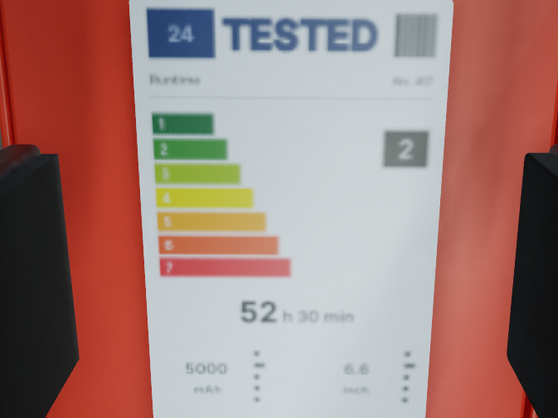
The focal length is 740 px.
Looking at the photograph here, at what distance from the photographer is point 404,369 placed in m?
0.125

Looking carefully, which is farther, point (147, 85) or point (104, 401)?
point (104, 401)

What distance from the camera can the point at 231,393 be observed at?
0.127 meters

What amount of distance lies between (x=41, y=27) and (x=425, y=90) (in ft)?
0.193

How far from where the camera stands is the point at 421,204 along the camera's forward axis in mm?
116

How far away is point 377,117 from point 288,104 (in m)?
0.014

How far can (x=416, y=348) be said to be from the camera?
0.123m

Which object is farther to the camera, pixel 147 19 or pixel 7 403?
pixel 147 19

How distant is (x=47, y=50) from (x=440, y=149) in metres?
0.062

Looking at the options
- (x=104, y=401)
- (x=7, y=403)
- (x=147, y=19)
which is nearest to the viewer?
(x=7, y=403)

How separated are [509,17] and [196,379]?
7.7 centimetres

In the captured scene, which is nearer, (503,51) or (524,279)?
(524,279)

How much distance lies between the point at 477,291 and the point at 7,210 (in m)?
0.079

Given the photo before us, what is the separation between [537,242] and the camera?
0.084m

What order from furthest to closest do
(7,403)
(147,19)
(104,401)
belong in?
(104,401) → (147,19) → (7,403)

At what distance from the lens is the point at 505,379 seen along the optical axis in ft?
0.421

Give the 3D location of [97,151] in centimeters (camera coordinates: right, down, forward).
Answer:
(-2.9, -0.9, 11.8)

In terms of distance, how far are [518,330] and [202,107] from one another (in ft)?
0.181

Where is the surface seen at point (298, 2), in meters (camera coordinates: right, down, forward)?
(0.003, -0.030, 0.107)

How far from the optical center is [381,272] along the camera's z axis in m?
0.119

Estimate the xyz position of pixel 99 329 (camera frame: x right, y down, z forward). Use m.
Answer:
(-0.031, 0.021, 0.128)

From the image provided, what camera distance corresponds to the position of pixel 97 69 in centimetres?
11.4

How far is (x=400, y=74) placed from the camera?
0.360 feet
